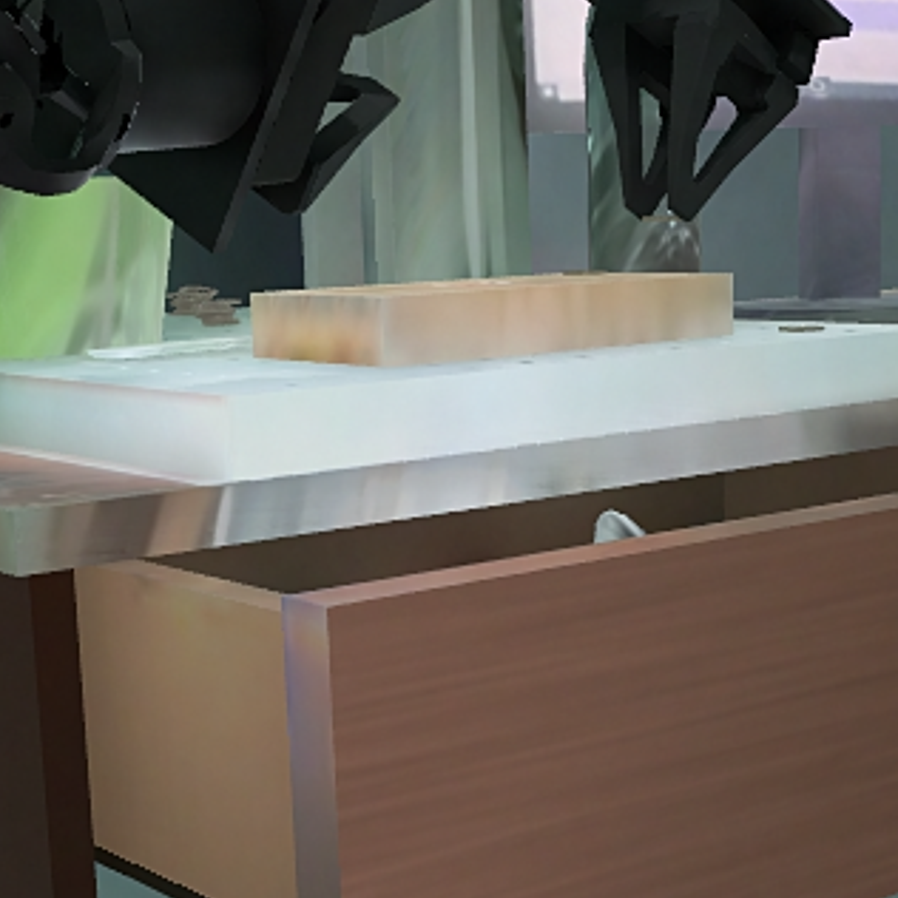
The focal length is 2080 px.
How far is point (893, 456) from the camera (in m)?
1.133
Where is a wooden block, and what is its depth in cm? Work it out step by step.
Position in the image: (504, 325)
Edges: (253, 334), (733, 303)
Size in pixels = √((733 - 253)² + (334 - 303)²) = 481 px
Physical size ≈ 20.0 cm
Depth = focal length × physical size / size in pixels = 2080 × 20.0 / 481 = 86.5 cm
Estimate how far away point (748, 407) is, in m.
0.831
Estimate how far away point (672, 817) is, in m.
0.627
